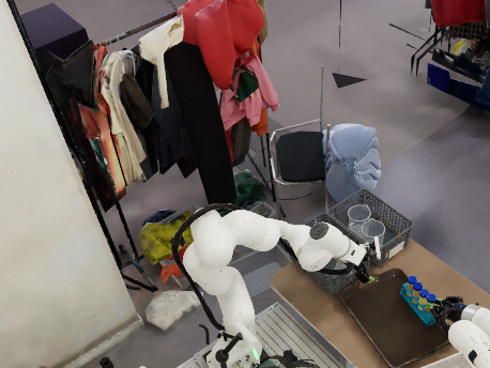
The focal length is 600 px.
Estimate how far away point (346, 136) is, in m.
3.261
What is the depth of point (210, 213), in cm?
191.1
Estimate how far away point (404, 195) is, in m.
3.987
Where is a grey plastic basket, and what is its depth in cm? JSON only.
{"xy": [393, 247], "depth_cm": 243.8}
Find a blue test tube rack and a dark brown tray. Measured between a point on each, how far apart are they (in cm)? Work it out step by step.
Blue test tube rack: at (428, 317), depth ≈ 220.6 cm
Dark brown tray: at (406, 333), depth ≈ 222.6 cm
Offset in the image plane ≈ 9.9 cm
Depth offset = 222.6 − 220.6 = 2.0 cm
Total distance = √(offset in the image plane² + depth offset²) = √(9.9² + 2.0²) = 10.1 cm
